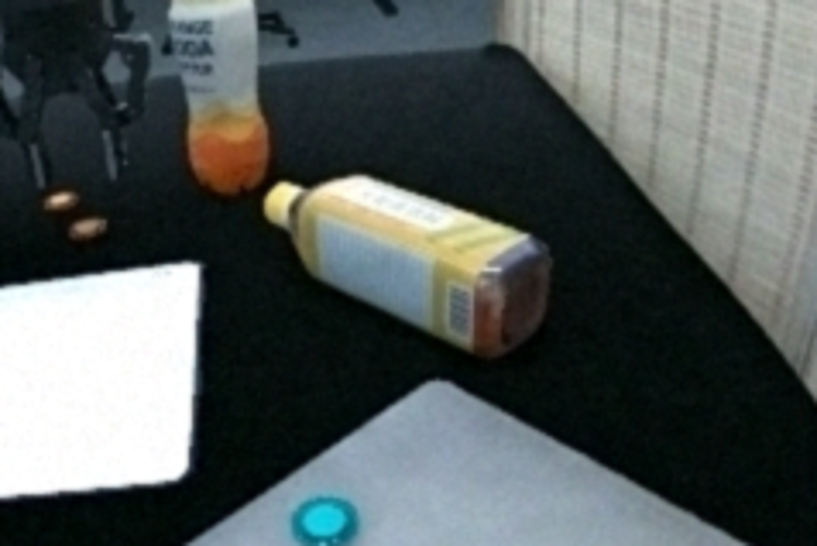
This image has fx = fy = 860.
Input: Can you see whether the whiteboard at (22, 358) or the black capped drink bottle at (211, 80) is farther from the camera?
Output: the black capped drink bottle
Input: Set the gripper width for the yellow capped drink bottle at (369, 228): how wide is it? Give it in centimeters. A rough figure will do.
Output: 7 cm
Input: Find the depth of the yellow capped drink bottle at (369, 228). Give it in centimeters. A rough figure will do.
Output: 50 cm
